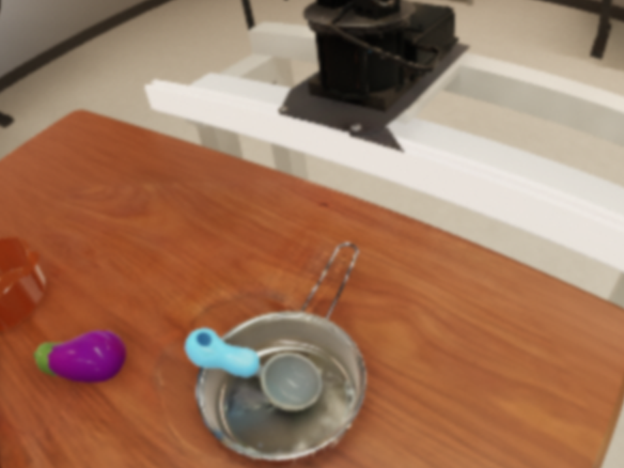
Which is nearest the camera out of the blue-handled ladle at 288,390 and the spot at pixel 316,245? the blue-handled ladle at 288,390
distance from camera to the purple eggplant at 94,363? roughly 30.0 cm
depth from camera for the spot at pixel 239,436 roughly 27.0 cm
